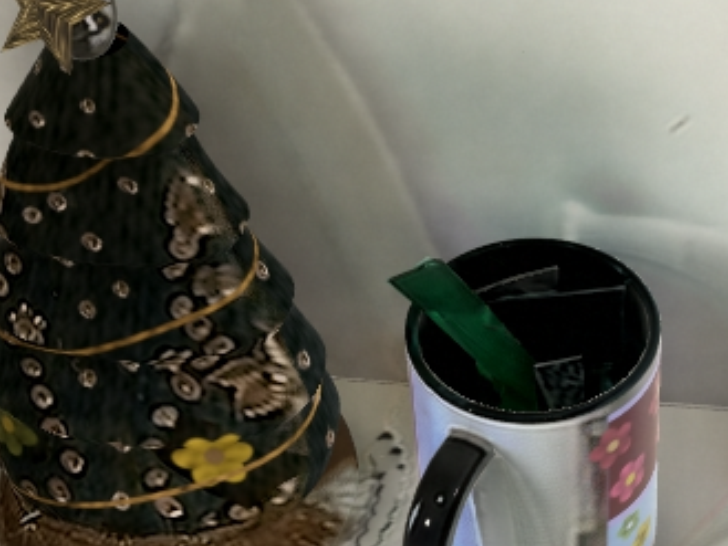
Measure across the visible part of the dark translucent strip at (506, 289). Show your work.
Physical span ≈ 2.6 cm
Endpoints: (478, 295), (557, 279)
Apparent span = sqrt((557 - 478)^2 + (295 - 279)^2) = 81 px
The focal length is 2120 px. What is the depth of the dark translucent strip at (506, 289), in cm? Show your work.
Distance = focal length * physical span / apparent span = 2120 * 2.6 / 81 = 68.0 cm
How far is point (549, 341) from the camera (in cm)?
69.8
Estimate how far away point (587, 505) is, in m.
0.673
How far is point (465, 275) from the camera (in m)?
0.696
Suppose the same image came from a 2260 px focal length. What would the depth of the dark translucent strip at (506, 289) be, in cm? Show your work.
Distance = focal length * physical span / apparent span = 2260 * 2.6 / 81 = 72.5 cm
